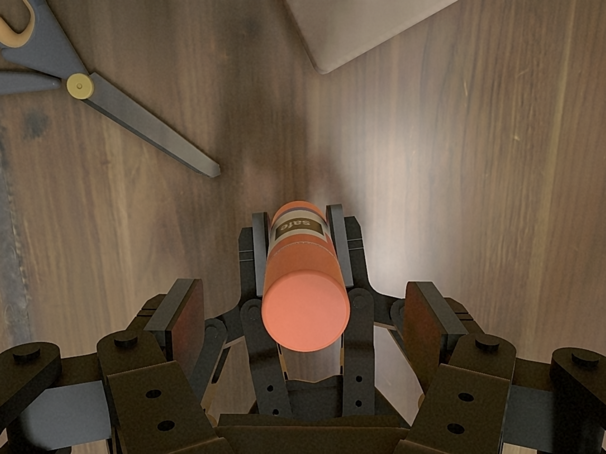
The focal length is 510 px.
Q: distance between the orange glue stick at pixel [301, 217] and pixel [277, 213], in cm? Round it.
3 cm
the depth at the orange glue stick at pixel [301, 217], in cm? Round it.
21 cm
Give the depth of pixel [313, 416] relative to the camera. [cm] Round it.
20 cm
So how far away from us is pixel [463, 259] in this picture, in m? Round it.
0.35 m
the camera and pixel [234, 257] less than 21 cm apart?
No
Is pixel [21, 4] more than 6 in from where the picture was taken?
Yes
